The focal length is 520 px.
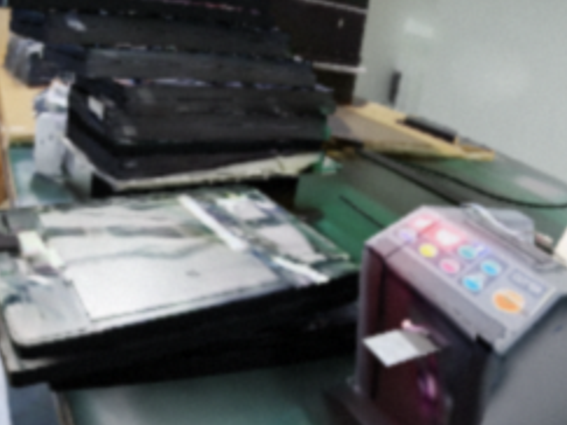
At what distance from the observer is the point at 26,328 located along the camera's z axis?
22.6cm

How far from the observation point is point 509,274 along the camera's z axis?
0.247 meters

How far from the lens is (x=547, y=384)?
26.2 centimetres

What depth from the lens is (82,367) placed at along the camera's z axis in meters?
0.241

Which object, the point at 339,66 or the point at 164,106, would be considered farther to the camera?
the point at 339,66

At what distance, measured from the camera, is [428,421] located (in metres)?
0.288

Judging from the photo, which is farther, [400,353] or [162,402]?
[162,402]

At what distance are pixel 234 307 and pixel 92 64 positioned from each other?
0.221 meters

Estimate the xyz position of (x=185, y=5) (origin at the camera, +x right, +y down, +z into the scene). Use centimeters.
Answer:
(-7.5, -17.1, 39.8)

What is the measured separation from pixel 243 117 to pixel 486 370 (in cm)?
33.4

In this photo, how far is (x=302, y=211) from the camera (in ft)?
2.179

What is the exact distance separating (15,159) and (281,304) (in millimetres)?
515

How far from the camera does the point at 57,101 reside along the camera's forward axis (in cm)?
57.0

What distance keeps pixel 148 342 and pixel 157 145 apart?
8.74 inches

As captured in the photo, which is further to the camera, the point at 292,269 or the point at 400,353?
the point at 292,269

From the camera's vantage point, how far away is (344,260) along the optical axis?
1.215 feet

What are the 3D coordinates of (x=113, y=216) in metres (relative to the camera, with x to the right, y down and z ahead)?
(-0.121, 0.002, 0.355)
